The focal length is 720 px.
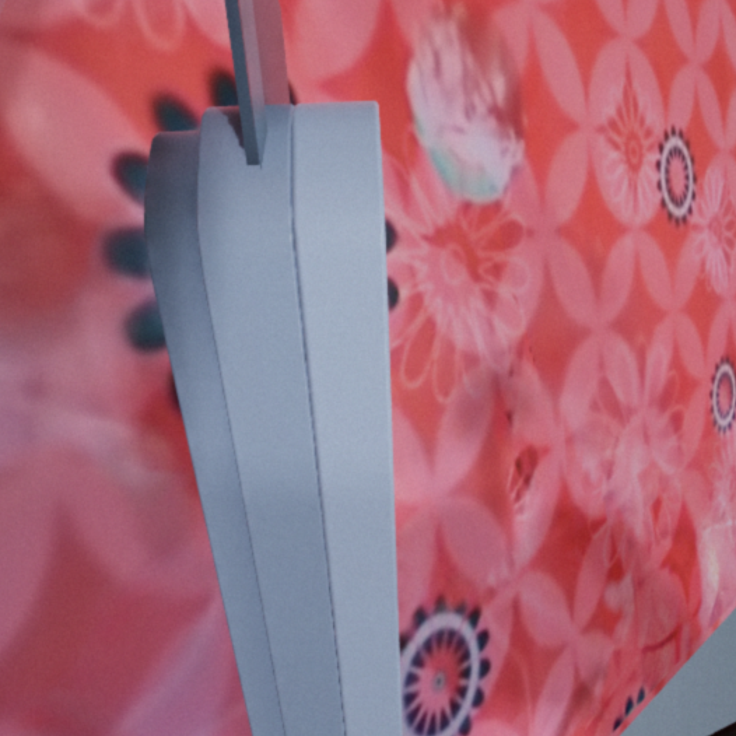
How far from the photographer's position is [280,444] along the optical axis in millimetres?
36

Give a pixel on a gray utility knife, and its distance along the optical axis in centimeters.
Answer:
[283, 409], 3.5 centimeters

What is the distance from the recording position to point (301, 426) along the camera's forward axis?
0.04 metres

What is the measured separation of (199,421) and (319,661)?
18mm

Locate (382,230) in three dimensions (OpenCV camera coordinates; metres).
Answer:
(0.001, -0.006, 0.031)

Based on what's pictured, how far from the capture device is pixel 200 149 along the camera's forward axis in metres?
0.03

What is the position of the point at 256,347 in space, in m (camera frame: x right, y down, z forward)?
(-0.005, -0.001, 0.033)

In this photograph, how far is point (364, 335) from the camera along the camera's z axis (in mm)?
33

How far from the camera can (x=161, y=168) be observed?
0.03 m

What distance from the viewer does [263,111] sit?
0.103ft

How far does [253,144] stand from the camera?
0.101 ft

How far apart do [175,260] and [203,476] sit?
0.01m

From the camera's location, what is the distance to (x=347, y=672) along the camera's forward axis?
45 mm
